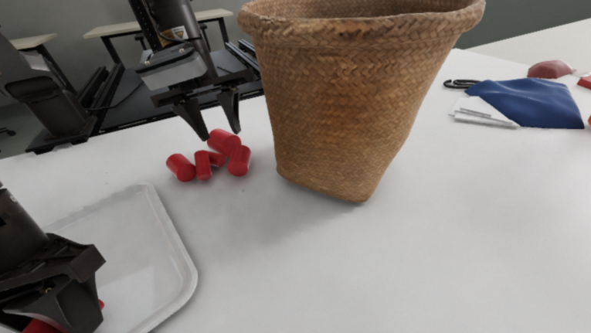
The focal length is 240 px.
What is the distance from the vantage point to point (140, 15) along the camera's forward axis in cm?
53.9

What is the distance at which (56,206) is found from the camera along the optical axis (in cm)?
39.9

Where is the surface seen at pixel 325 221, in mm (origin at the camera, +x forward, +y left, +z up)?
(328, -42, -77)

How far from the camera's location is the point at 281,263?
28.6 cm

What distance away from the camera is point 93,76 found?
988mm

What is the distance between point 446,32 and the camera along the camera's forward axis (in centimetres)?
18.5

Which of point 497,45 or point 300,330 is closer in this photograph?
point 300,330

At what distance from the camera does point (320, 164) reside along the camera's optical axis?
302 mm

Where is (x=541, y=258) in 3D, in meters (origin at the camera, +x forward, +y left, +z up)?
(0.263, -0.275, -0.103)

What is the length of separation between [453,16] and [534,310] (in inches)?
10.98

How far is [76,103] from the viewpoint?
58.7 cm

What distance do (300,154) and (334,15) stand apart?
238 mm

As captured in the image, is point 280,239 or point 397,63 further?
point 280,239

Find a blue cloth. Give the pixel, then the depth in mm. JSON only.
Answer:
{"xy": [515, 103], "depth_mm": 481}

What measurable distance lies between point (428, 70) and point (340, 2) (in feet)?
0.728

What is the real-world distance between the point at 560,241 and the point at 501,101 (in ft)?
1.103

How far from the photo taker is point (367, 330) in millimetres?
226

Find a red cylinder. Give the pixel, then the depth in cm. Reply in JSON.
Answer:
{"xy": [187, 169], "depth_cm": 40.6}

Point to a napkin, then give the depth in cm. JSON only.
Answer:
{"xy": [491, 110], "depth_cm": 49.4}

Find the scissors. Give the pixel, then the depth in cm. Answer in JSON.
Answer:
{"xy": [457, 85], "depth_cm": 61.9}

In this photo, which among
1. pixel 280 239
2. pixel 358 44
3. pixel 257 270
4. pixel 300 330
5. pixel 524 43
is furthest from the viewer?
pixel 524 43
